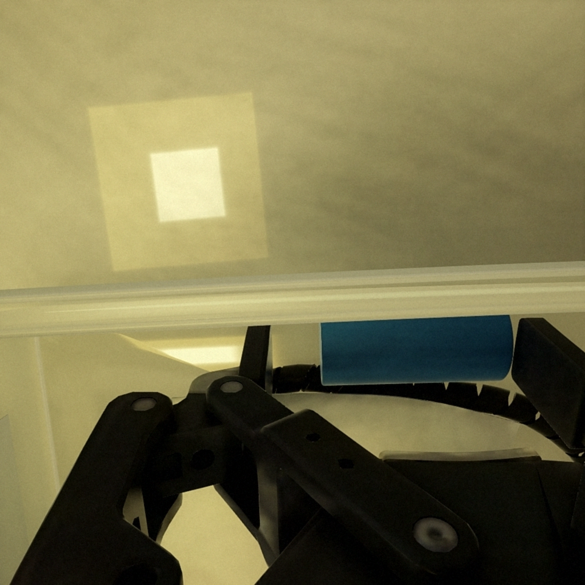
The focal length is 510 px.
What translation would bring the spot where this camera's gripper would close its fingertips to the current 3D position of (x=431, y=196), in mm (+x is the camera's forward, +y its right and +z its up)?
(8, 17, 48)

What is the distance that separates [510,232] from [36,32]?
0.578 feet

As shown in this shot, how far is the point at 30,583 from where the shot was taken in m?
0.07

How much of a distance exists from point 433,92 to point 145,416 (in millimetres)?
139

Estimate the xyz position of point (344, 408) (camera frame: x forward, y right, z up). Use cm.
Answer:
(17.9, 1.8, -4.1)

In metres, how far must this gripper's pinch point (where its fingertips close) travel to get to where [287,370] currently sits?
0.04

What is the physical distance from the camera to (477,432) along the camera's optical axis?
7.08 inches

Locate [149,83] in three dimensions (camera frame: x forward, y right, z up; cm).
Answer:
(17.4, -4.9, 7.1)

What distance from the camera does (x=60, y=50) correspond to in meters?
0.17

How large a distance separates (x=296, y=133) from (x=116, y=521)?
0.444 feet

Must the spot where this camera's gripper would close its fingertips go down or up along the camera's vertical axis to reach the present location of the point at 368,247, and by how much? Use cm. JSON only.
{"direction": "up", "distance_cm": 3.1}

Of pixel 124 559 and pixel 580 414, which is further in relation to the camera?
pixel 580 414

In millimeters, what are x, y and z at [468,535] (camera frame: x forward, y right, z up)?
(70, 24, -33)

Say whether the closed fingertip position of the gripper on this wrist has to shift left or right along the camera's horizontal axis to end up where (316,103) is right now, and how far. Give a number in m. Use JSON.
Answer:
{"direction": "left", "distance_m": 0.023}

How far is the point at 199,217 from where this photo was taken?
182 millimetres

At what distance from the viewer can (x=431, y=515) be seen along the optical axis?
0.07 m

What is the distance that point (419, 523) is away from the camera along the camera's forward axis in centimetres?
7.2

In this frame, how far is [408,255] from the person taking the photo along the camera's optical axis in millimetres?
183

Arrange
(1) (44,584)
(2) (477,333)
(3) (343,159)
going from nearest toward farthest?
(1) (44,584)
(2) (477,333)
(3) (343,159)

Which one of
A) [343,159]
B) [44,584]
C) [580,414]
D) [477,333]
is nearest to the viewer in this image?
[44,584]

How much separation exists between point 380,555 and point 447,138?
5.63 inches

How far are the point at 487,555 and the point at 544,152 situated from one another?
5.71 inches

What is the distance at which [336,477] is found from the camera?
3.19 inches

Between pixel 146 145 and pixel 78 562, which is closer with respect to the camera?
pixel 78 562

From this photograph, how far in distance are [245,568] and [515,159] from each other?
17.7 centimetres

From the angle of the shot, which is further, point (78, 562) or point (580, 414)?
point (580, 414)

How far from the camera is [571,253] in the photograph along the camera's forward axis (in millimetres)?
182
